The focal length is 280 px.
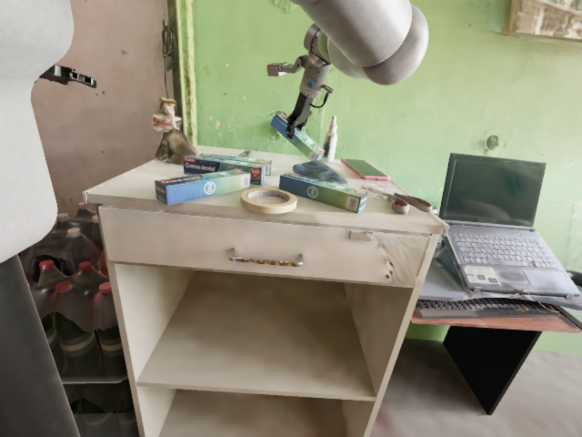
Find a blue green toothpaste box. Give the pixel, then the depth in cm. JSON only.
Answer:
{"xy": [175, 194], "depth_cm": 46.8}

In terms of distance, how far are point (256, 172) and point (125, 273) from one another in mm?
358

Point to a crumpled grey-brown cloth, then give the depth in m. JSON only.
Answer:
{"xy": [179, 148], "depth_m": 0.717}

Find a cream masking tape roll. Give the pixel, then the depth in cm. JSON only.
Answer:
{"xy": [248, 203], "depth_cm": 47.7}

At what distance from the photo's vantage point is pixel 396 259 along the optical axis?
52.8cm

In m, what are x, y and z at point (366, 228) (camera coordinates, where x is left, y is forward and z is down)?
(-0.141, 0.513, 0.019)

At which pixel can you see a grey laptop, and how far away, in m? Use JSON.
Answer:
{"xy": [488, 196], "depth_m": 0.929}

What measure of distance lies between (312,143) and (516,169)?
69.1cm

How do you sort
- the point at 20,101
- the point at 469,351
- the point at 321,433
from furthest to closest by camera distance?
the point at 469,351, the point at 321,433, the point at 20,101

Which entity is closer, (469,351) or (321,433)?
(321,433)

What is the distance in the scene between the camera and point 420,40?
32.8 centimetres

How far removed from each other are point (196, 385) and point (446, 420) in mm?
1021

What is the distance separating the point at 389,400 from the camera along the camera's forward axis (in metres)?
1.151

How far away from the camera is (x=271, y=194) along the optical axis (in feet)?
1.822

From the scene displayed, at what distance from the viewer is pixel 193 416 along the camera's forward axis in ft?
3.099

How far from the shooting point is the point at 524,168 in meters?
0.916

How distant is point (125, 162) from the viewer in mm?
1094

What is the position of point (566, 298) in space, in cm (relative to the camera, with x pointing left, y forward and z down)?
(-79.5, 79.5, 22.9)

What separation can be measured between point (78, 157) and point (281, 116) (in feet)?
2.759

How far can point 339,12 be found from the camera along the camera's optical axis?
25.5 cm

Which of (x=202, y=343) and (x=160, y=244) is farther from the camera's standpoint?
(x=202, y=343)

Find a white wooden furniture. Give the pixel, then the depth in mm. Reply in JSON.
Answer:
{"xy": [293, 248], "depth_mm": 517}
